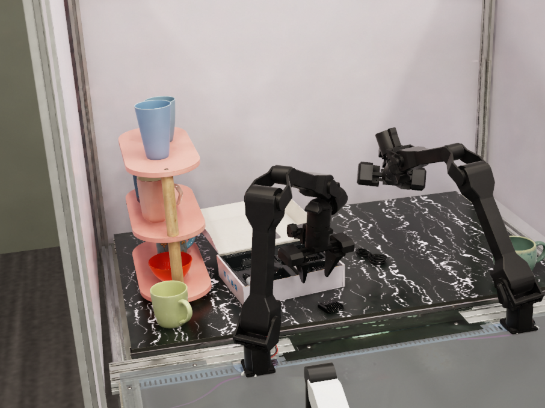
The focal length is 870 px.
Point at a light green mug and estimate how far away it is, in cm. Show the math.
Position in the image: (161, 294)
Opposite edges: (166, 280), (176, 327)
Size in the image = sqrt((176 - 166)**2 + (327 - 280)**2) = 48 px
Physical size ~ 11.8 cm
Depth = focal length * physical size / size in the image = 870 * 11.8 / 48 = 213.9 cm
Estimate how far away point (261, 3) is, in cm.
248.0
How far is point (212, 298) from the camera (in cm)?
220.5
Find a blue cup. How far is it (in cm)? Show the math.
Position in the image: (156, 123)
Opposite edges: (152, 99), (152, 159)
Size in the image = 159 - 99 = 60 px
Physical size ~ 14.8 cm
Depth = focal length * physical size / size in the image = 870 * 14.8 / 60 = 214.6 cm
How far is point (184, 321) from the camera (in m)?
2.047
